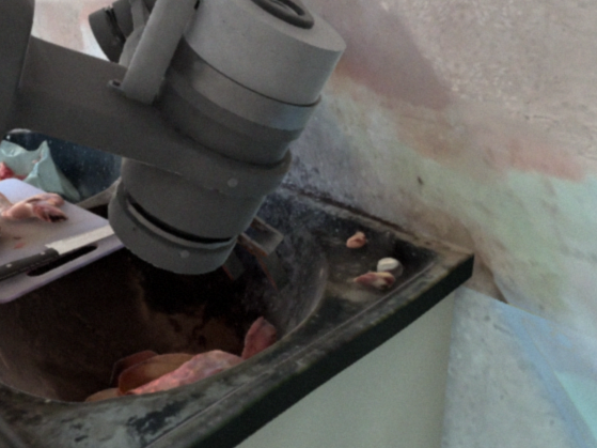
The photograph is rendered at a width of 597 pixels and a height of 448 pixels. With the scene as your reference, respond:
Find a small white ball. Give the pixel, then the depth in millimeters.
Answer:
(393, 266), 725 millimeters

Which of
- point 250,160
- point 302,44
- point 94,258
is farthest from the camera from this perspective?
point 94,258

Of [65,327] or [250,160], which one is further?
[65,327]

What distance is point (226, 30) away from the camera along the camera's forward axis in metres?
0.27

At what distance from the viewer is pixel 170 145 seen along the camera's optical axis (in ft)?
0.94

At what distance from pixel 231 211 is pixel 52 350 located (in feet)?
2.04

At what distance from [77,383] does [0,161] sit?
536 mm

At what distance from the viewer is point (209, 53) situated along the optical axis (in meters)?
0.28

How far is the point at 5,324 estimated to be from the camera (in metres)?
0.79

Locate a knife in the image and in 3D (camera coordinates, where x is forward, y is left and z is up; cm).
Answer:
(1, 275), at (73.1, 35.2, -6.1)

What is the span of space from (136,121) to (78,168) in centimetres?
104.3

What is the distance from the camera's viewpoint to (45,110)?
0.26m

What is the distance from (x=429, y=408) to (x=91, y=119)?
686 mm

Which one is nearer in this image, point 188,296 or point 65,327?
point 65,327

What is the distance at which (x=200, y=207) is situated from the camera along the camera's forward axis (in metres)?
0.31

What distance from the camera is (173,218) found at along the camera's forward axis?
31.2 centimetres

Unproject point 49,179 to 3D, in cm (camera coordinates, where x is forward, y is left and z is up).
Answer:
(109.6, 44.1, 8.0)

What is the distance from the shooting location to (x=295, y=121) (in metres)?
0.30

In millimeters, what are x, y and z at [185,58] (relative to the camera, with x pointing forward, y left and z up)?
(283, 52, 76)
